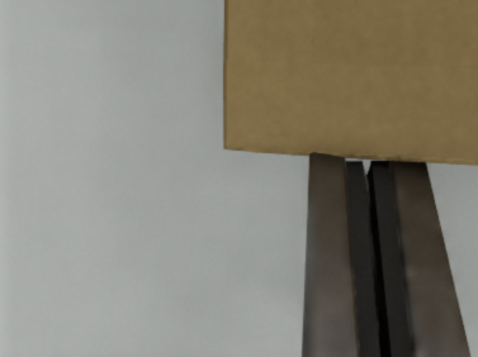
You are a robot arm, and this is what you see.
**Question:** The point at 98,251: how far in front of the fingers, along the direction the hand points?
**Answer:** 3.7 cm

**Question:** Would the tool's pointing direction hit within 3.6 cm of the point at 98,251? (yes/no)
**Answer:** No

